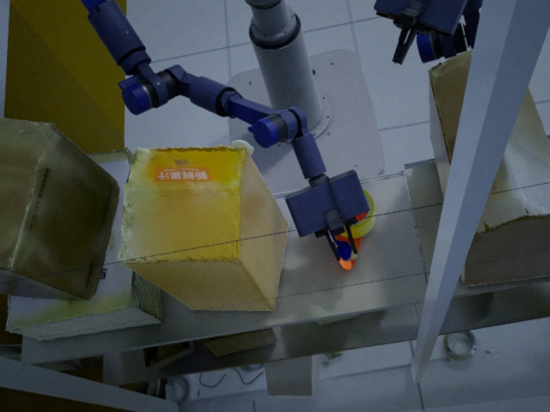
**I'd like the distance from the camera to the surface at (103, 31). I need it in centimeters.**
125.3 cm

**Find how much deeper the surface at (340, 178) is than the yellow cardboard box at (207, 191) in this image. I need it in centimeters.**
17.6 cm

**Taking depth into account, what's the distance between the surface at (103, 31) and the yellow cardboard box at (207, 191), in centimeters?**
53.2 cm

**Less than 70 cm from the camera: is that where the surface at (66, 211) is?**
no

**distance from camera to the surface at (119, 314), in centimeters?**
116.8 cm

